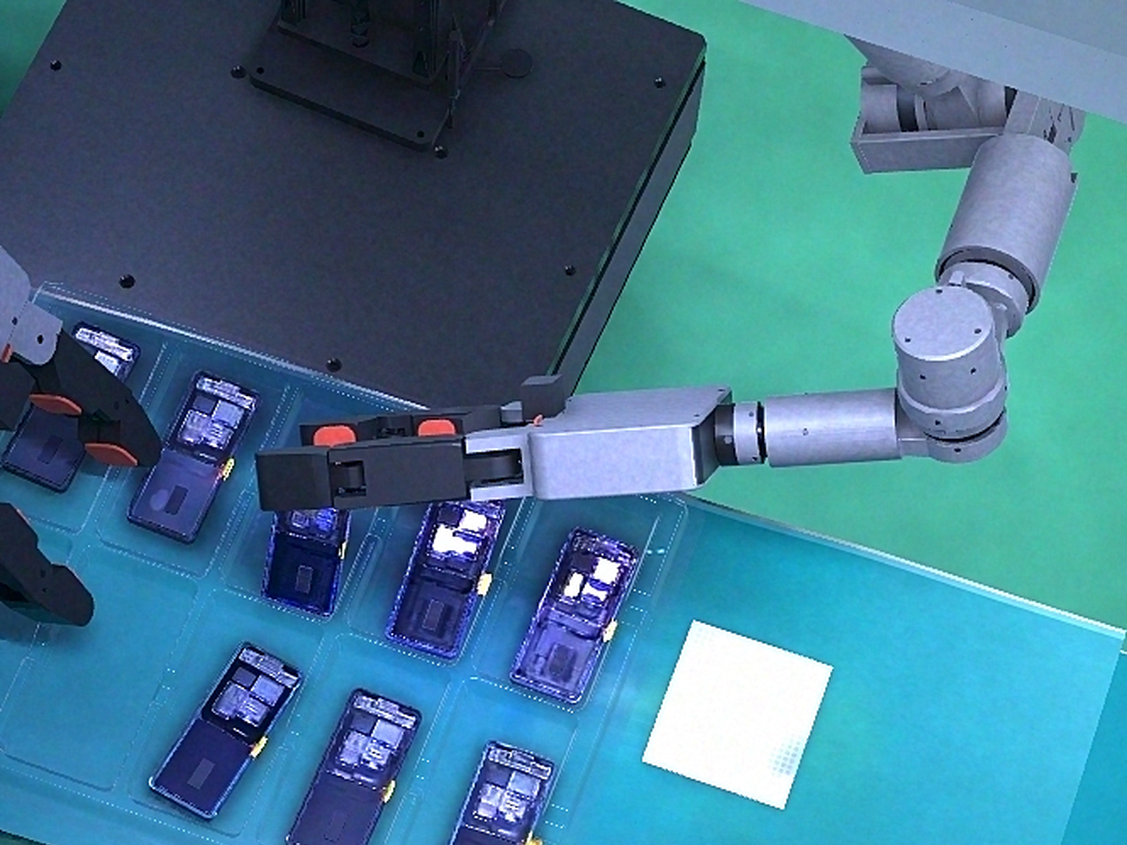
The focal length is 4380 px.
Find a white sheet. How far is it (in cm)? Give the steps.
Pixel: (739, 696)
Edge pixels: (667, 690), (806, 738)
Size in pixels = √((806 - 667)² + (738 - 690)²) = 147 px
True size ≈ 10.3 cm
Distance = focal length × true size / size in pixels = 4380 × 10.3 / 147 = 306.9 cm
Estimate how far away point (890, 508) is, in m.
4.035
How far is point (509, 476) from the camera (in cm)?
290.2
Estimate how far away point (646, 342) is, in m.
4.090
